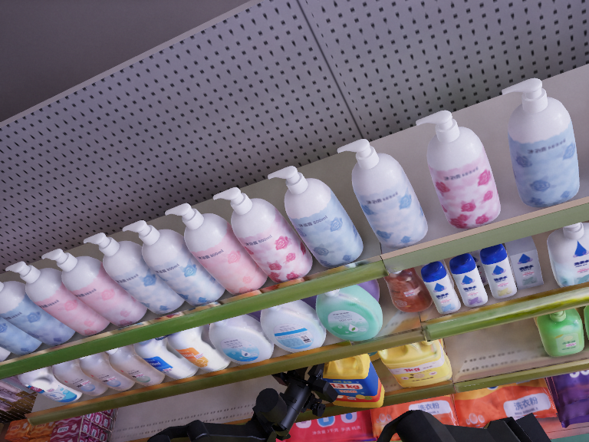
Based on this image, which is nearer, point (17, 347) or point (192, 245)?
point (192, 245)

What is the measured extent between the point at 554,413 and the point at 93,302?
4.373 ft

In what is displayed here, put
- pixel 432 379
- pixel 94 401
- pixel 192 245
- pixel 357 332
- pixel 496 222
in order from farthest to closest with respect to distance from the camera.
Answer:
pixel 94 401 → pixel 432 379 → pixel 357 332 → pixel 192 245 → pixel 496 222

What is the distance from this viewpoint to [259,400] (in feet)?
3.873

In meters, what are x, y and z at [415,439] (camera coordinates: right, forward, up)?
(0.190, 0.809, -0.343)

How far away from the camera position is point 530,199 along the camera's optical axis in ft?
2.878

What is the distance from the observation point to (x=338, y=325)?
1163mm

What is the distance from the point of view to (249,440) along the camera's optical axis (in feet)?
3.859

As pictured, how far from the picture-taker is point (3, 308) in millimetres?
1118

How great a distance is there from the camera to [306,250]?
1.019 m

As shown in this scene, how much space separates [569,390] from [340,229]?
3.168ft

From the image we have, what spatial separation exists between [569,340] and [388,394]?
0.483m

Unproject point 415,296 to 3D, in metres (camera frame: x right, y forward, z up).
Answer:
(0.268, 1.140, -0.167)

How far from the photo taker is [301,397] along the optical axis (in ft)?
4.083

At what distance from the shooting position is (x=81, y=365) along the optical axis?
4.414 feet

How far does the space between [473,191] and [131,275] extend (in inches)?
26.30

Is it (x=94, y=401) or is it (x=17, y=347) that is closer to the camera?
(x=17, y=347)
